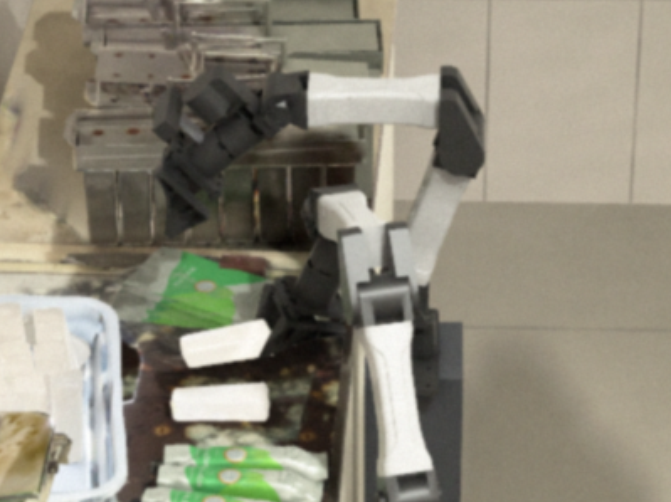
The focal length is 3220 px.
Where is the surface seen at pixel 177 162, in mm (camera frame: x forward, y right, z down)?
(4406, -216, -122)

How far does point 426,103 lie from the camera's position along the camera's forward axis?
434.2 centimetres

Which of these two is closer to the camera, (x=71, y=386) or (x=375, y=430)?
(x=71, y=386)

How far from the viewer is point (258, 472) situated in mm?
4305

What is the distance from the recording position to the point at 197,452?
14.252 ft

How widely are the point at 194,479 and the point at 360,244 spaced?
0.411 m

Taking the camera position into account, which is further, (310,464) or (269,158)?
(269,158)

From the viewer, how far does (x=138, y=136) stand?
4.778 meters

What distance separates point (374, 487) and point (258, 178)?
0.492 m

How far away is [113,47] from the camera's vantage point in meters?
4.840

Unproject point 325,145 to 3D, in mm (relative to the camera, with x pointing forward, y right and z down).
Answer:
(4726, -15, -155)

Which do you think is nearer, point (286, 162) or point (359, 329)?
point (359, 329)

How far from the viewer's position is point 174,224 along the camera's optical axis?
446.0 centimetres

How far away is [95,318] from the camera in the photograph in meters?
4.570

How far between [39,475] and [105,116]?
1.110 m

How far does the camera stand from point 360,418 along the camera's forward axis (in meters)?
5.011

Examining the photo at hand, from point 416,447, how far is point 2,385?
23.06 inches
